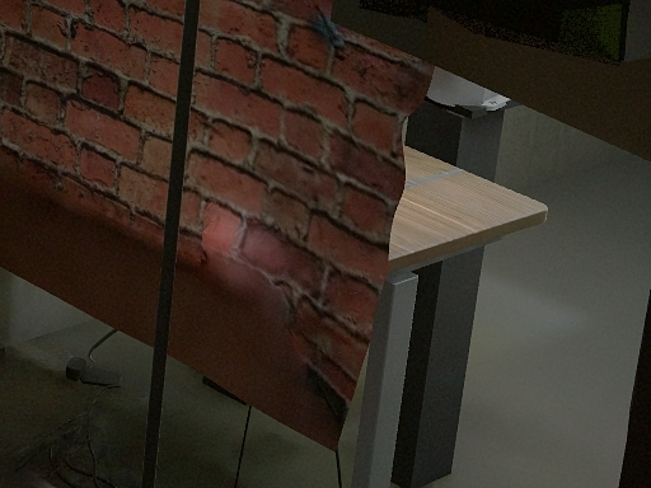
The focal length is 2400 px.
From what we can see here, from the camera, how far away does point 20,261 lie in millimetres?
4363

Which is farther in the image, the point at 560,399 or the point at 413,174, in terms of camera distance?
the point at 560,399

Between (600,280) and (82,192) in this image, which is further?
(600,280)

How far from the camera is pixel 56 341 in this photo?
5.699m

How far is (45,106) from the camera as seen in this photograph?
4.238 meters

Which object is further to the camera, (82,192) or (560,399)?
(560,399)

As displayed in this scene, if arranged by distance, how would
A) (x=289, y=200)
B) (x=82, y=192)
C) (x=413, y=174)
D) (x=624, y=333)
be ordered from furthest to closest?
(x=624, y=333) > (x=413, y=174) > (x=82, y=192) > (x=289, y=200)

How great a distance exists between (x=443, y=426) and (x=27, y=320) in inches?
42.81

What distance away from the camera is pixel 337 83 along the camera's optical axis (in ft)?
12.437

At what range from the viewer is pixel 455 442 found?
543.9 centimetres

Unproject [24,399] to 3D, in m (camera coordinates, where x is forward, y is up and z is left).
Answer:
(5.400, -0.351, 0.678)

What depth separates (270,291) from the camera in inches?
154.33

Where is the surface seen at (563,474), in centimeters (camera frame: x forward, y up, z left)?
(535.4, -51.5, -53.3)

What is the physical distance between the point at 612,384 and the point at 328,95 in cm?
220.2

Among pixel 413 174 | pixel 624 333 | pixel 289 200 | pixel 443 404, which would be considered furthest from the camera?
pixel 624 333

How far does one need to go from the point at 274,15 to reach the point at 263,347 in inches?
21.64

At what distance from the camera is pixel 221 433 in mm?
5352

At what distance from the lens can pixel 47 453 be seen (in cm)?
517.9

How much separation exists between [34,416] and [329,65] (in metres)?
1.797

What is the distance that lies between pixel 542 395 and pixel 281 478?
0.821 meters

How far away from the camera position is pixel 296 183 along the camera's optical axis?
388.5cm

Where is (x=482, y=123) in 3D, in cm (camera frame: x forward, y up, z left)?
(492.4, 24.7, -32.3)

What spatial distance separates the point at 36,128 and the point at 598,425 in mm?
1877
